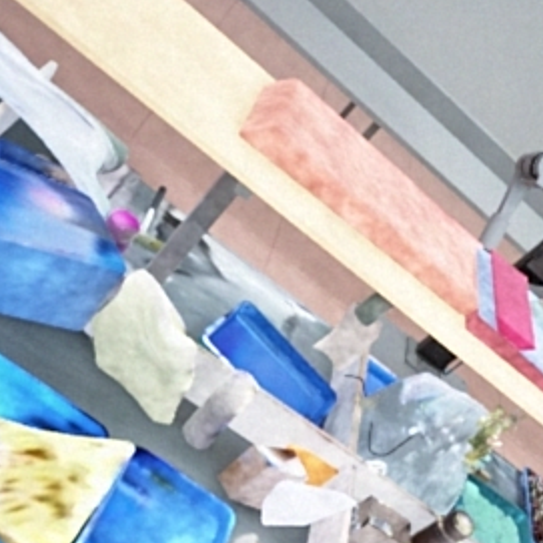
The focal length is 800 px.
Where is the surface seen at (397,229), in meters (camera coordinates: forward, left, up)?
(1.334, -0.208, 0.066)

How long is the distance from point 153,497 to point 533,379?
73.0cm

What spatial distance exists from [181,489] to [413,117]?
9.689 ft

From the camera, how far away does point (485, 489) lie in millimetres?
2170

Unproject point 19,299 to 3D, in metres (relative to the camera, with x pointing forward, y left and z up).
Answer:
(1.528, 0.467, -0.056)

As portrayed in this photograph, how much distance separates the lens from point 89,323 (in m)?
1.636

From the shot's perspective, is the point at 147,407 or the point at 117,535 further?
the point at 147,407

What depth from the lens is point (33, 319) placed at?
1.579 metres

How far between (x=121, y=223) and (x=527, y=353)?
0.804m

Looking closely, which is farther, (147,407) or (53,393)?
(147,407)

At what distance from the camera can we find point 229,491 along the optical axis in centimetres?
158.2

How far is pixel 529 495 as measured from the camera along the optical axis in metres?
2.304

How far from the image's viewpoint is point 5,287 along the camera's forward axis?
1.496m

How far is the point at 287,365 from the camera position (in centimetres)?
194.3

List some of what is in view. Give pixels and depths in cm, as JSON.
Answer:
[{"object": "long pink block", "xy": [325, 169], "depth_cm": 129.3}]

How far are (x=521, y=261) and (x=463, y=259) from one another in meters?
1.608

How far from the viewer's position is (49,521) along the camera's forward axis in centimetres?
125.0

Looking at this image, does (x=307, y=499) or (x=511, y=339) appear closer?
(x=511, y=339)
